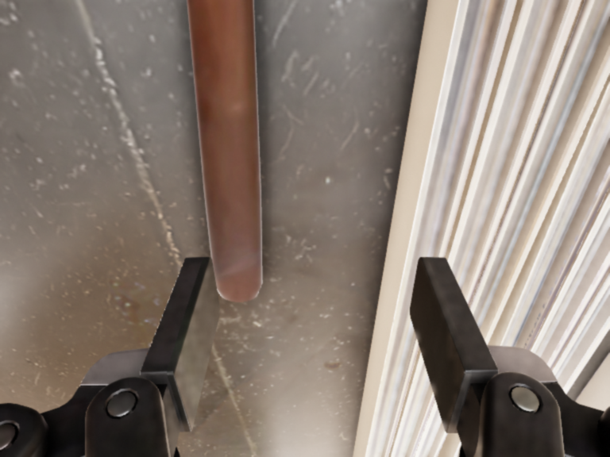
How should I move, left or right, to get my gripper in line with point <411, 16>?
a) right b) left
a

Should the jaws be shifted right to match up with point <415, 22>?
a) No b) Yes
b

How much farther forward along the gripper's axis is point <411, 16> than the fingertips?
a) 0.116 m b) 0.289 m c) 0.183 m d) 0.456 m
a

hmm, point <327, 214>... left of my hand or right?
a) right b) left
a

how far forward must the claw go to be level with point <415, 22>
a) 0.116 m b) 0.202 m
a

